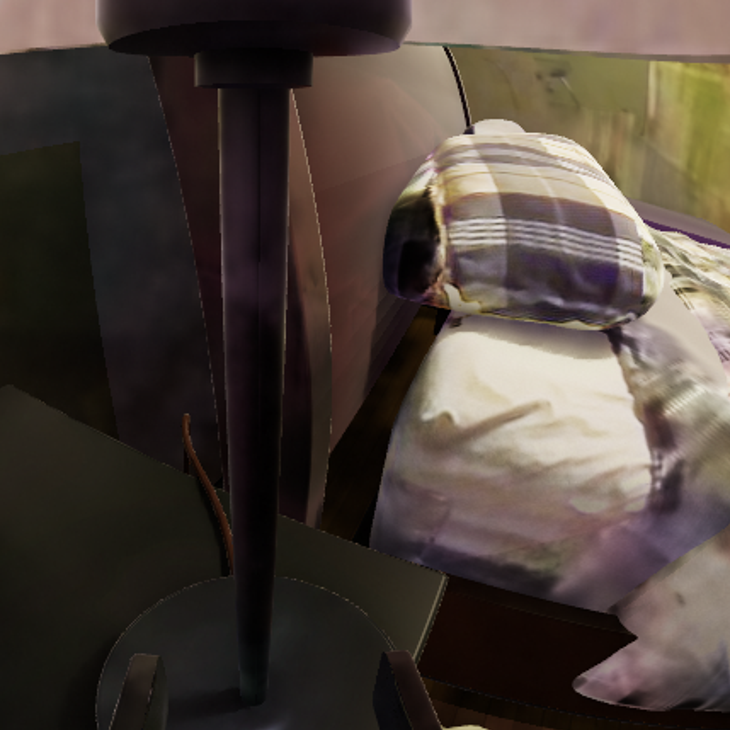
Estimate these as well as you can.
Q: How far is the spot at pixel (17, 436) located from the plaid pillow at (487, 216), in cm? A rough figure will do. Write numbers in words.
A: Fifty-four centimetres
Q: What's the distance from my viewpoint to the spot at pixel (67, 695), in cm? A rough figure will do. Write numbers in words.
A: Fifteen centimetres
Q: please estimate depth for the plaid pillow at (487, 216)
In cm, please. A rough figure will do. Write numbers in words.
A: Fifty-seven centimetres
